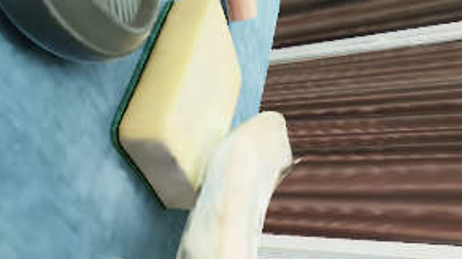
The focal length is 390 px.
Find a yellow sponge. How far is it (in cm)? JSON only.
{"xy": [181, 99], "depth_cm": 18.2}
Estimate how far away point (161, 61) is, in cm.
19.8
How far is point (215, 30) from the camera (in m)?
0.22
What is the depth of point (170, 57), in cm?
19.7
